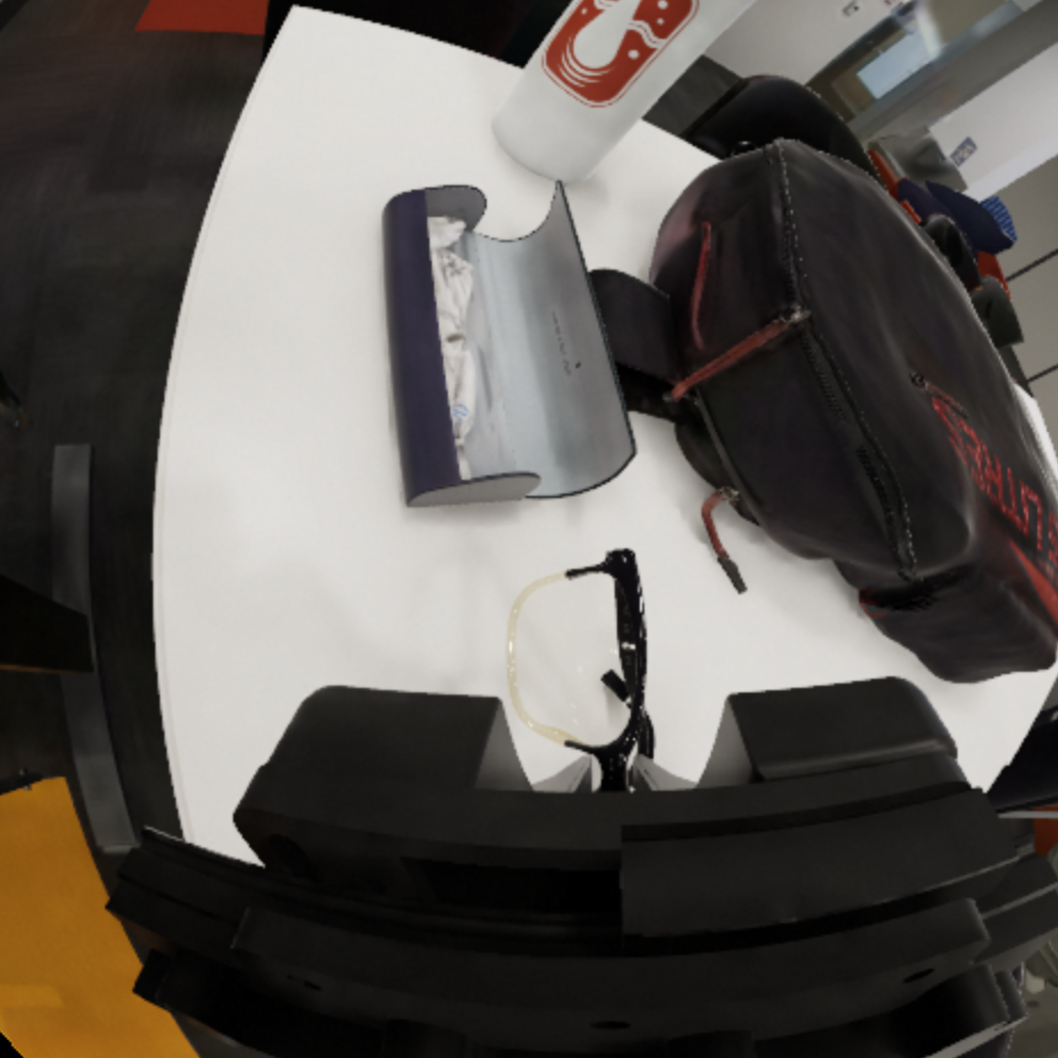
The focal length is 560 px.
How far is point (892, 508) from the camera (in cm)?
27.0
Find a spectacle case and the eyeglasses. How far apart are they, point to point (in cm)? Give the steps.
Spectacle case: pixel (547, 403), depth ≈ 28.8 cm
Eyeglasses: pixel (572, 679), depth ≈ 15.3 cm
Offset in the image plane ≈ 9.9 cm
Depth offset = 28.8 - 15.3 = 13.5 cm
Total distance = √(offset in the image plane² + depth offset²) = √(9.9² + 13.5²) = 16.7 cm
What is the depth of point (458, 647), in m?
0.221
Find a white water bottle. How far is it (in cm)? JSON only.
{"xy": [647, 3], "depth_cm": 24.2}
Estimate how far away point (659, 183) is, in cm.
45.7
